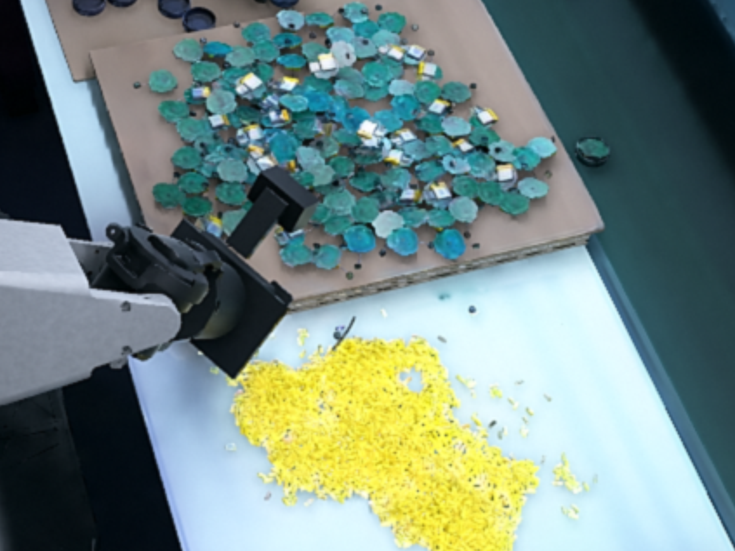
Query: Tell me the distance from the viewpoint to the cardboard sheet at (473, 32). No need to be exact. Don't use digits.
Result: One hundred forty-one centimetres
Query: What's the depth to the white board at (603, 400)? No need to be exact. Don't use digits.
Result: One hundred twenty-three centimetres
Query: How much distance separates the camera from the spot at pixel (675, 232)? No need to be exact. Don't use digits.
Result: One hundred thirty-five centimetres
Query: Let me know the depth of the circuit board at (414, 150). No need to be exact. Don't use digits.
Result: One hundred thirty-one centimetres
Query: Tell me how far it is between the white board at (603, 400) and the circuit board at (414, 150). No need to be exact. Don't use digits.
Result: Twenty-six centimetres
